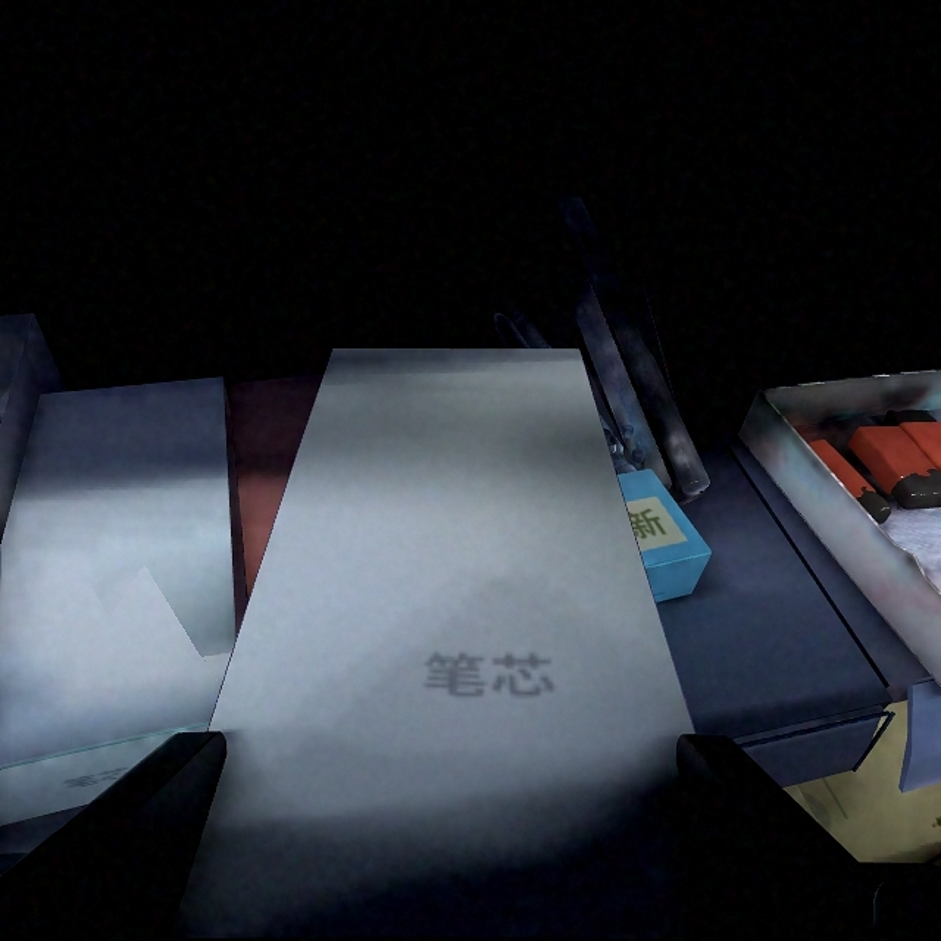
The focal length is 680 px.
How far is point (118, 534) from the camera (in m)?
0.207
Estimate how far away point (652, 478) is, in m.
0.252
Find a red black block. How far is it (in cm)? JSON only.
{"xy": [897, 475], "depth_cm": 28.4}
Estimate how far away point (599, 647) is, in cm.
10.6
